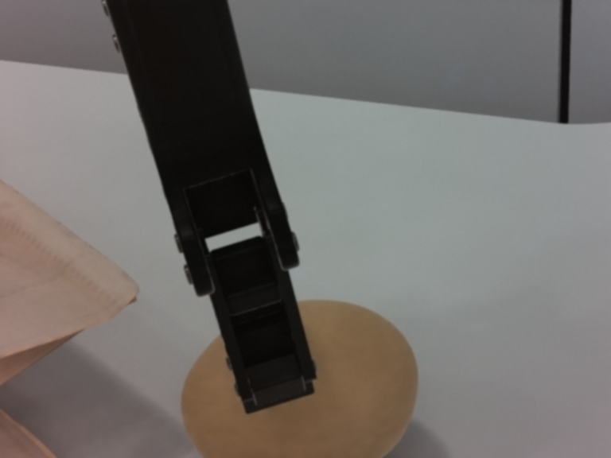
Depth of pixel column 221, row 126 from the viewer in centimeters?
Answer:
48.9
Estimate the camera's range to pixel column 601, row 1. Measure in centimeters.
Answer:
82.3
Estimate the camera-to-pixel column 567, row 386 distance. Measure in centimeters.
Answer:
68.7
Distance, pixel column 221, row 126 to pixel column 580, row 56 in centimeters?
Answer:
36.9
